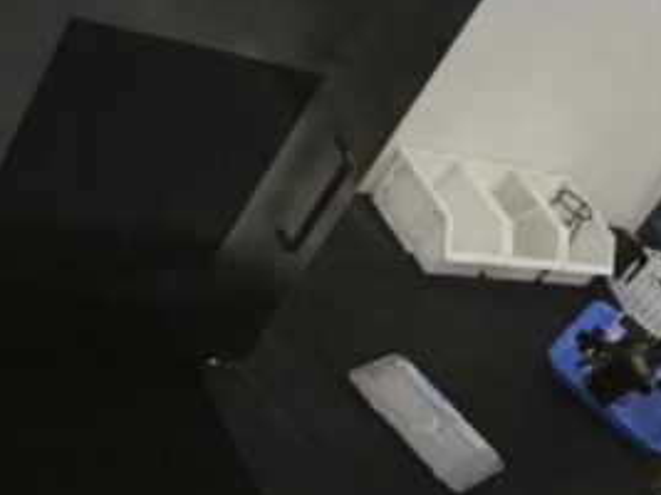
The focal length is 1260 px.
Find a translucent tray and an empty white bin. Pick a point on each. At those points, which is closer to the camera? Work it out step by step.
Translucent tray: pixel (409, 394), depth ~ 193.8 cm
Empty white bin: pixel (441, 243), depth ~ 221.0 cm
Compare the depths: 193.8 < 221.0
Answer: translucent tray
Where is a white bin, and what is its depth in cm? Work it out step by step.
Position in the image: (533, 251)
Edge pixels: (506, 165), (529, 279)
Span in pixels = sqrt((529 - 506)**2 + (279 - 165)**2) = 116 px
True span ~ 24.0 cm
Depth = focal length * true span / span in pixels = 1260 * 24.0 / 116 = 260.7 cm
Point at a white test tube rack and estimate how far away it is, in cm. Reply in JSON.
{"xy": [652, 310], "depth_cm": 256.3}
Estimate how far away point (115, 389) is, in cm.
158.0
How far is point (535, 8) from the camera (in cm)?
219.5
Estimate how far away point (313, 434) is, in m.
1.739
